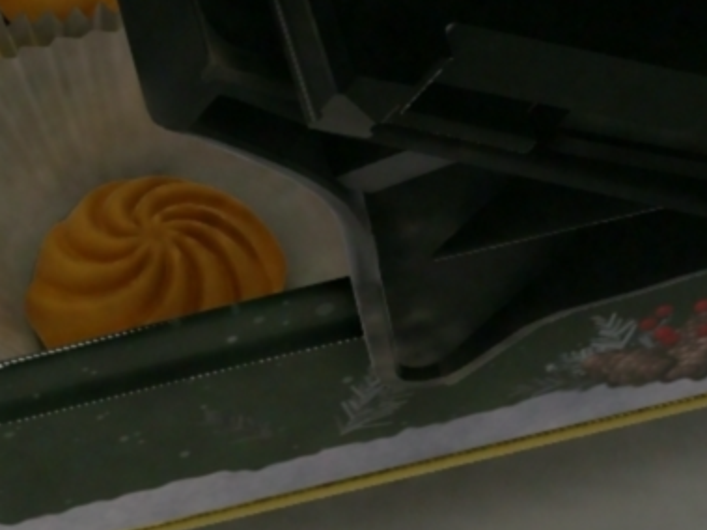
Please tell me the depth of the spot at (198, 424) as seen from the camera.
a: 50 centimeters b: 112 centimeters c: 75 centimeters
a
Which is at less depth: the spot at (581, 413) or the spot at (159, 109)?
a: the spot at (581, 413) b: the spot at (159, 109)
b
As seen in the photo, which lies farther from the camera: the spot at (152, 387) or the spot at (579, 12)?
a: the spot at (579, 12) b: the spot at (152, 387)
b
Roughly how far is the spot at (416, 362) from the spot at (198, 424) in the actual scene?
a: 4 centimeters b: 7 centimeters c: 14 centimeters
a
depth from camera for the spot at (122, 135)
a: 86 centimeters b: 56 centimeters
b
Between the spot at (152, 387) and the spot at (579, 12), what's the distance?
a: 3 centimeters b: 8 centimeters c: 5 centimeters d: 12 centimeters
d
